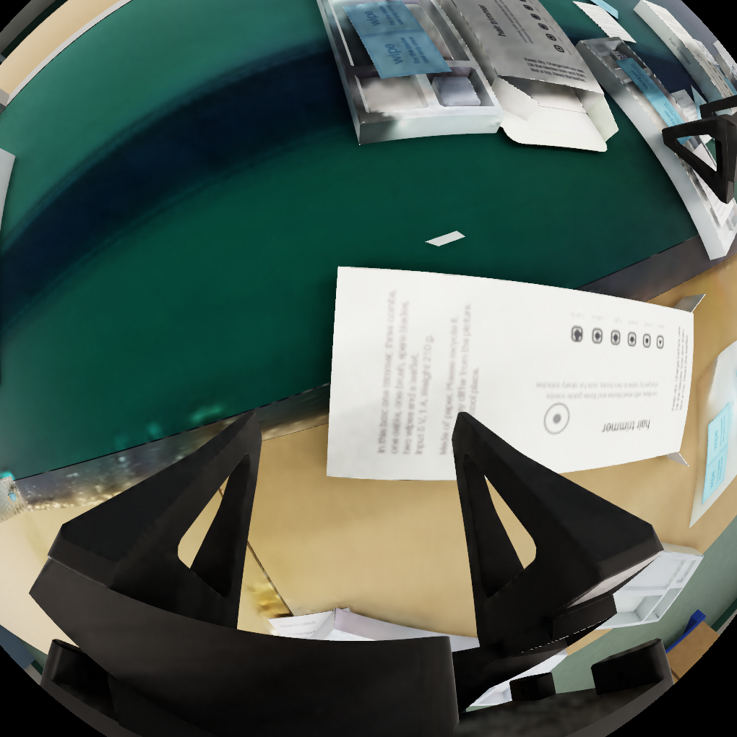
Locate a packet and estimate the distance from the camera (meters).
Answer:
(381,29), 0.142 meters

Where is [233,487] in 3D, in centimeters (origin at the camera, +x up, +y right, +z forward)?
(-3.9, -4.3, 9.4)

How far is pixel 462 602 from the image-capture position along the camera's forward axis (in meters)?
0.204

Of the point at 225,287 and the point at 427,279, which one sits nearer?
the point at 427,279

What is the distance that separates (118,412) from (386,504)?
0.670 ft

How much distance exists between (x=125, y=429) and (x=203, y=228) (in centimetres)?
15.8

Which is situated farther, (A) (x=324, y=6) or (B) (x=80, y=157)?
(B) (x=80, y=157)

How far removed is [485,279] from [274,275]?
0.121 m

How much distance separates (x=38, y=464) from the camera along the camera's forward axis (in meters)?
0.195

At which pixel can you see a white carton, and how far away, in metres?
(546, 367), 0.155 metres

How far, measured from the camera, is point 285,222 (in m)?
0.180

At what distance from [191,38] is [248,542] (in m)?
0.452

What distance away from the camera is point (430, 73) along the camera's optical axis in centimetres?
15.3

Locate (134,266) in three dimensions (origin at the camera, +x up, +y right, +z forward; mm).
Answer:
(70, -168, 181)

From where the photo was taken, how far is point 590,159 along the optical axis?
0.176m

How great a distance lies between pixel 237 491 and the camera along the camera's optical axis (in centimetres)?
9.3

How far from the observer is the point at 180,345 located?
18.6 cm

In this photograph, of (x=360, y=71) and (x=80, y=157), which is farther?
(x=80, y=157)

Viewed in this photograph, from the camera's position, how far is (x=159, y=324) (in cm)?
18.5
